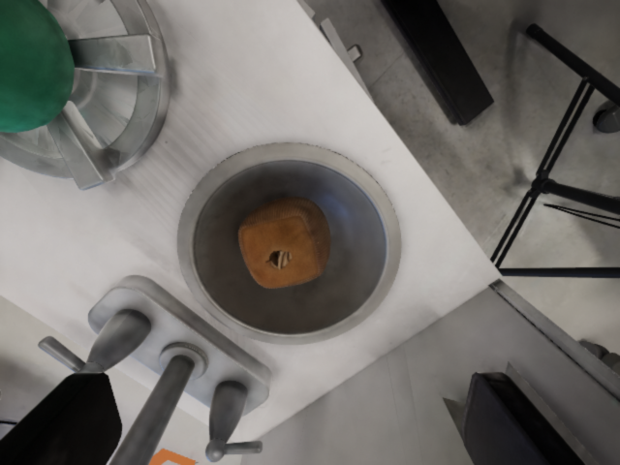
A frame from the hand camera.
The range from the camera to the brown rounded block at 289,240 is 20.9 centimeters.
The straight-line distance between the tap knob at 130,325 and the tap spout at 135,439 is 6.9 centimeters.
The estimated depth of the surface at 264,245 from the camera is 21.0 centimeters.
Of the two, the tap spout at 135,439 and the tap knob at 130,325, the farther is the tap knob.
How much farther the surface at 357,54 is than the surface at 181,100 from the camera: 9.7 centimeters.
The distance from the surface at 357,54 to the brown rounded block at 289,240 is 19.5 centimeters.
